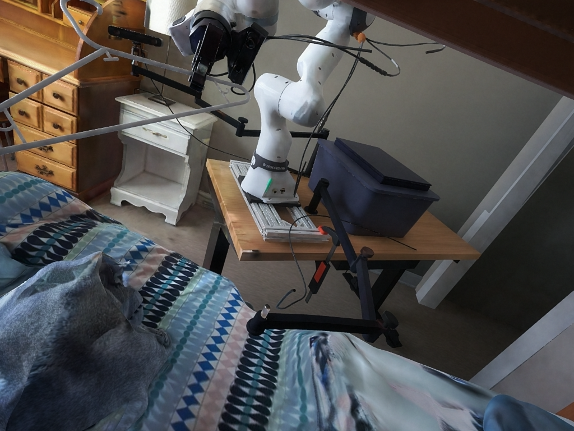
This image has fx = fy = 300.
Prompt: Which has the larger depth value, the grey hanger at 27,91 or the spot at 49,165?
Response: the spot at 49,165

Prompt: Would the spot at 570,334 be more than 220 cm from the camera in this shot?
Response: no

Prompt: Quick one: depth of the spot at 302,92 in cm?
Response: around 90.0 cm

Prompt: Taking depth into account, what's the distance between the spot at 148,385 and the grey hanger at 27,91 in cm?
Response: around 54.7 cm

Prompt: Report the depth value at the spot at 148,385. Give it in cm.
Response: around 60.7 cm

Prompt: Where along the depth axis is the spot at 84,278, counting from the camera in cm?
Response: around 54.1 cm

